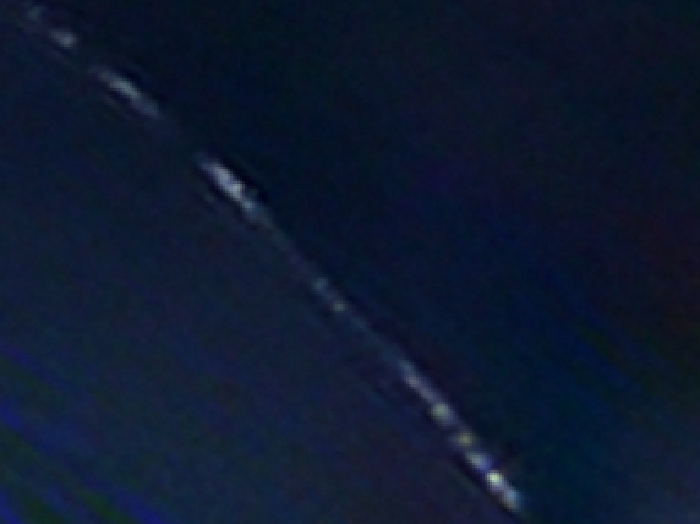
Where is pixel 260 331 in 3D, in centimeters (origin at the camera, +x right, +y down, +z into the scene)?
(-1.0, 0.8, 44.5)

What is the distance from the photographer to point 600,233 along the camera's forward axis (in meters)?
0.451

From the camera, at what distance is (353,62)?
466mm

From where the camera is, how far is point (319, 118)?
0.462m

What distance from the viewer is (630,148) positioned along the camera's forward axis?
45.7 cm

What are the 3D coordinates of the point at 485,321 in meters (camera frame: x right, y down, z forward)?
(0.015, 0.007, 0.444)

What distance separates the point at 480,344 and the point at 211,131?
0.044m

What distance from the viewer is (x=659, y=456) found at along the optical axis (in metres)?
0.433

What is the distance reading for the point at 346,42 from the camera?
18.44 inches

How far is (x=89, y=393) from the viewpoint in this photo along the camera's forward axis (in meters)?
0.442

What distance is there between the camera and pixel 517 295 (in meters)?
0.446

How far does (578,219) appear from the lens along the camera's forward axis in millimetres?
452

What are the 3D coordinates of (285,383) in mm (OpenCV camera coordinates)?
(-7, 13, 441)

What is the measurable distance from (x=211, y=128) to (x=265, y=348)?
32mm
